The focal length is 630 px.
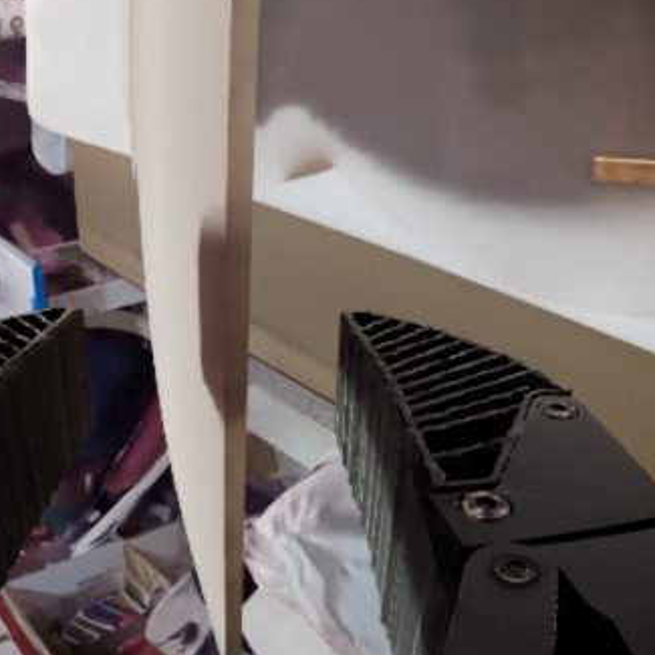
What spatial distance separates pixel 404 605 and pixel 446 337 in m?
0.05

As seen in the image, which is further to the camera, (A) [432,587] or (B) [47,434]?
(B) [47,434]

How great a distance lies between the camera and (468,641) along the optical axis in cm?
4.2

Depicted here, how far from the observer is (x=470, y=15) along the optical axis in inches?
20.81

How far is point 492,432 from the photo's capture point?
0.251ft

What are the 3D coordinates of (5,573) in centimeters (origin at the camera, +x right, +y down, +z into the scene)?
(-4.3, 3.6, 7.6)

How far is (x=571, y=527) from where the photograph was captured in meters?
0.05

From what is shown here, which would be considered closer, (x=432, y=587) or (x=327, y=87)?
(x=432, y=587)

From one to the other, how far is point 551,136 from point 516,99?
4.6 centimetres

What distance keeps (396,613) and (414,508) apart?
0.02m

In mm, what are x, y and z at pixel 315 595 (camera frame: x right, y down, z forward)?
(-16, 552, 1230)

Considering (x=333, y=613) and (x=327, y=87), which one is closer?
(x=327, y=87)

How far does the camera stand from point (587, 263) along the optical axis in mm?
531

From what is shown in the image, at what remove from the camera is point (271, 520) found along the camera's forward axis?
4.434ft

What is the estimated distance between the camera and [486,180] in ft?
1.90

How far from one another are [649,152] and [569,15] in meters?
0.13

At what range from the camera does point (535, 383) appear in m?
0.09
